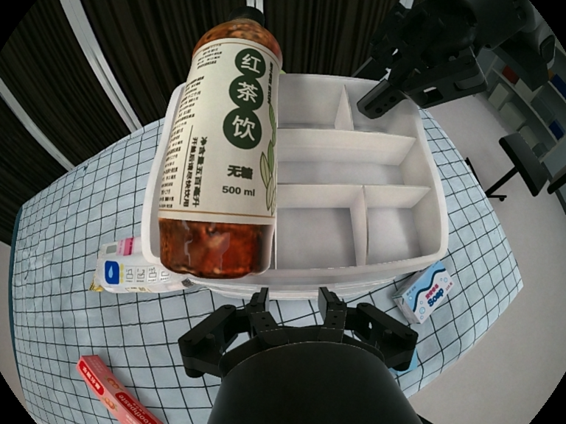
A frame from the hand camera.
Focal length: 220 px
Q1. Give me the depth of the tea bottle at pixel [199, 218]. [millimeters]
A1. The distance between the lens and the tea bottle at pixel [199, 218] is 93 millimeters.

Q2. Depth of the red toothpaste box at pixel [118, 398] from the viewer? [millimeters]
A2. From where the picture was taken, the red toothpaste box at pixel [118, 398] is about 198 millimeters away.

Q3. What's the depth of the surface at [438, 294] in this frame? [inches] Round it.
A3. The estimated depth of the surface at [438, 294] from the camera is 11 inches.

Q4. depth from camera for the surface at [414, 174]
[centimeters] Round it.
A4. Measured from the camera, the surface at [414, 174] is 16 centimeters away.

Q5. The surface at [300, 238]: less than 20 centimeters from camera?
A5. yep

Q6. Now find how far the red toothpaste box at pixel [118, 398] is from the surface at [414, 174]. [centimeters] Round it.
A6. The actual distance between the surface at [414, 174] and the red toothpaste box at pixel [118, 398] is close to 50 centimeters.

